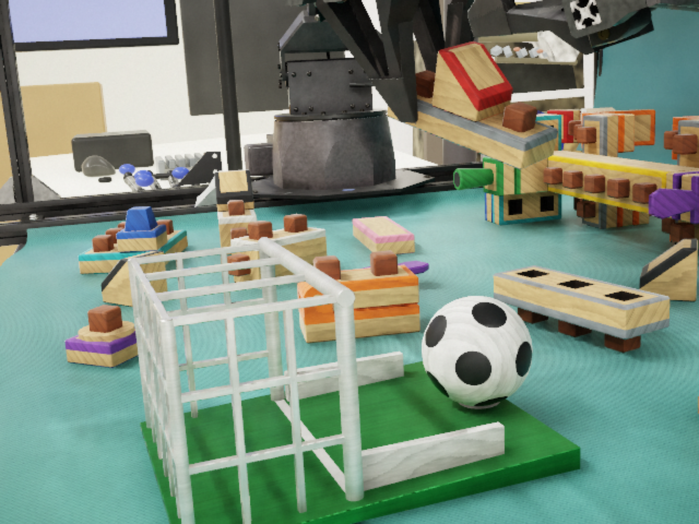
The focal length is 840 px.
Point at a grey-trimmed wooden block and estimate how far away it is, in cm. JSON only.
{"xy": [510, 144], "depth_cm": 43.5}
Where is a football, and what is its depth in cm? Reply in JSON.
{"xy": [494, 360], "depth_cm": 31.5}
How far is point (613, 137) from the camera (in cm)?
70.3
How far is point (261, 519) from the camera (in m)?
0.27
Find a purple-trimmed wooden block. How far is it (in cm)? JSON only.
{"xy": [99, 346], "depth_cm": 42.9}
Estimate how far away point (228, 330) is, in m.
0.25
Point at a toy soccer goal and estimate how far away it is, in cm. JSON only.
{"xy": [414, 450], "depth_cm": 28.1}
